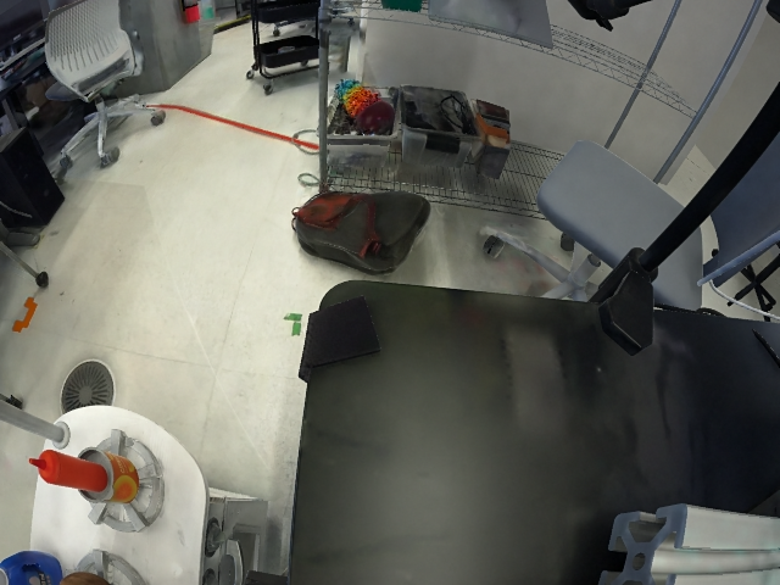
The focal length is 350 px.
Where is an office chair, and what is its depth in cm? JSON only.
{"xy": [605, 221], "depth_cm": 65.6}
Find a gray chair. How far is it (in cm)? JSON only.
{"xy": [105, 160], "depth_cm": 125.9}
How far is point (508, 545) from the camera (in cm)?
10.2
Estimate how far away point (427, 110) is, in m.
1.285
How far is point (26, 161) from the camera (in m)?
0.849
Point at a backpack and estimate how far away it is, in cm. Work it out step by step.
Position in the image: (367, 221)
Edges: (297, 235), (420, 232)
Apparent size = √((420 - 297)² + (235 - 232)²) = 123 px
True size ≈ 37.3 cm
Distance from the camera = focal length × true size / apparent size = 350 × 37.3 / 123 = 106.1 cm
